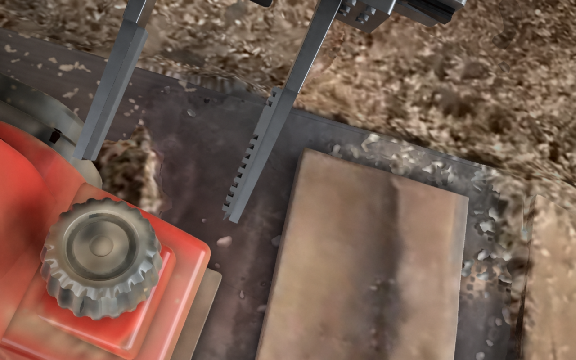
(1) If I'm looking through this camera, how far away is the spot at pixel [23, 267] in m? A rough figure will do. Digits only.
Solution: 0.26
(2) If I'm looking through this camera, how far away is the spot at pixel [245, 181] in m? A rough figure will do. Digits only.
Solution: 0.26
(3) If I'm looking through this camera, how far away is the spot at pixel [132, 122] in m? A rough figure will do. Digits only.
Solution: 0.36
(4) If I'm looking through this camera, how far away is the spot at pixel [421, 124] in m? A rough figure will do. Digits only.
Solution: 0.43
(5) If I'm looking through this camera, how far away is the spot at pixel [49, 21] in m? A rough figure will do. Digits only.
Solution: 0.40
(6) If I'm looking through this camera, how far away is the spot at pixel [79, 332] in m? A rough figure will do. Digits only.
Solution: 0.26
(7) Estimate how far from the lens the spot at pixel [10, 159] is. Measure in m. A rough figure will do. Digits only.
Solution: 0.24
